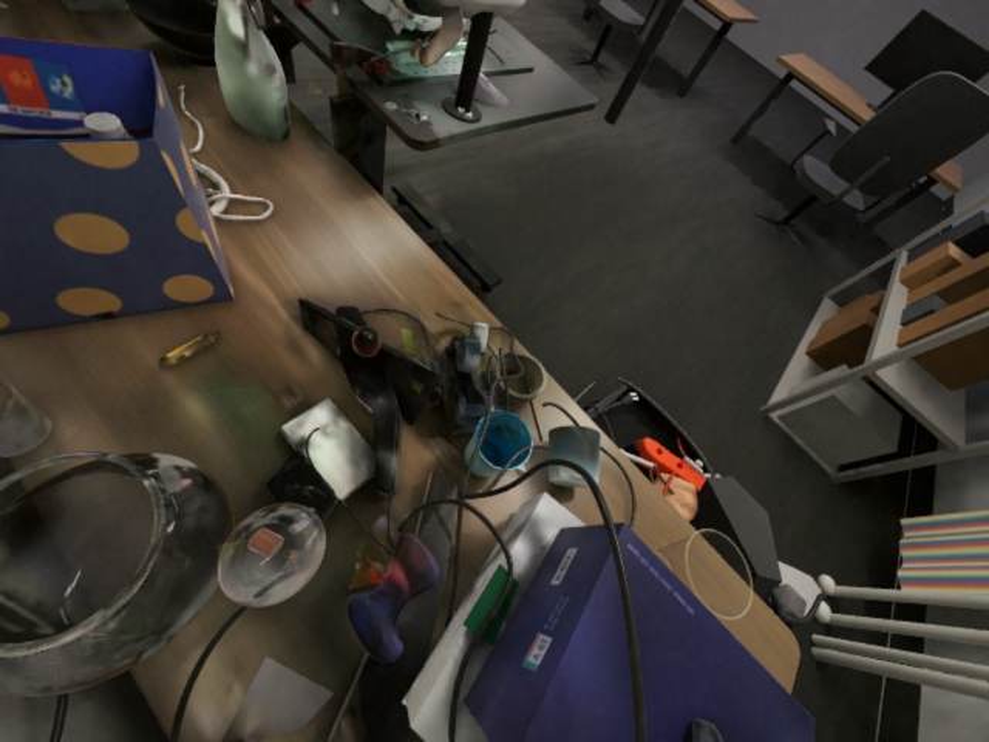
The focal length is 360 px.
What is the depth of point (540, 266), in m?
1.70
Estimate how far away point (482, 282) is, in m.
1.41
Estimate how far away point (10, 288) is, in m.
0.39
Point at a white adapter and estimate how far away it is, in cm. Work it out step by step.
Position in the image: (339, 445)
Edge pixels: (303, 412), (362, 485)
Size in pixels = sqrt((362 - 303)^2 + (485 - 412)^2) = 94 px
Physical size ≈ 12.2 cm
Distance from the camera = focal length * physical size / size in pixels = 360 * 12.2 / 94 = 46.7 cm
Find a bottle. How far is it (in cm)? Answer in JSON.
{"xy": [241, 78], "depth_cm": 62.7}
